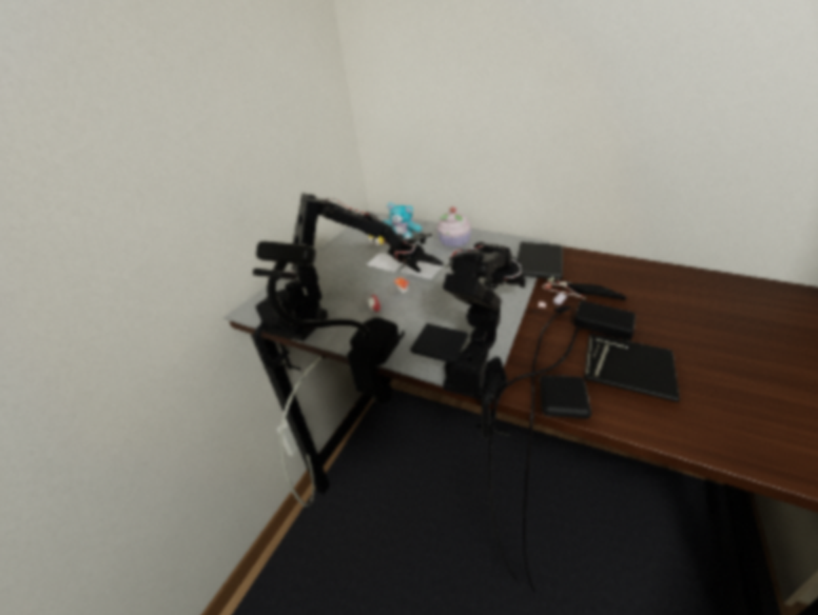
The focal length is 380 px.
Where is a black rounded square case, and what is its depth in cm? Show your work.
Location: (560, 404)
Opposite edges: (540, 396), (587, 396)
Size in the image = 587 - 540 = 47 px
True size ≈ 7.4 cm
Distance = focal length * true size / size in the image = 380 * 7.4 / 47 = 59.8 cm
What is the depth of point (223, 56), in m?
0.735
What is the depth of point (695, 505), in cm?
112.7
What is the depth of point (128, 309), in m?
0.651
